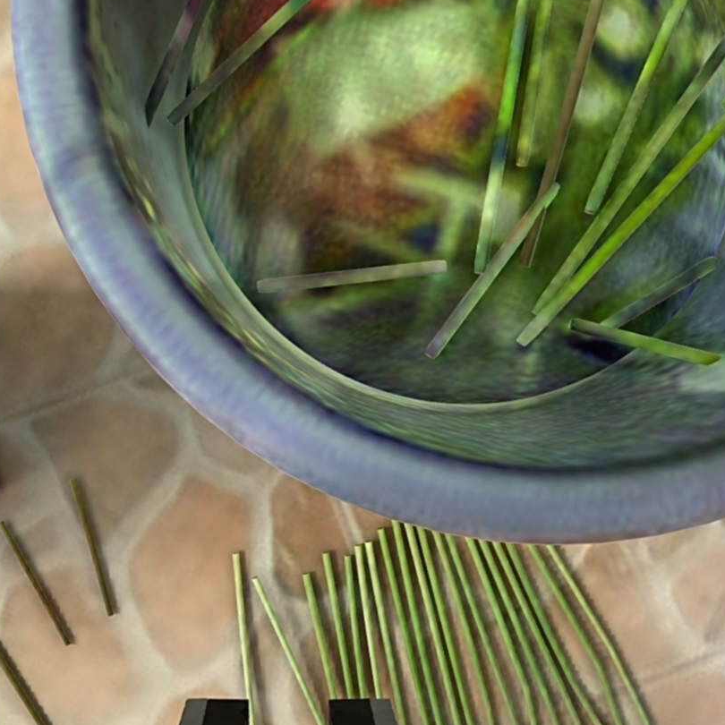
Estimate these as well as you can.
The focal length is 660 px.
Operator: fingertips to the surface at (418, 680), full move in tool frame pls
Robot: You'd move 0.081 m right, 0.123 m down and 0.256 m forward.
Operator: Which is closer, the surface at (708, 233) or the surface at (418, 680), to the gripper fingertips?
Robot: The surface at (708, 233) is closer.
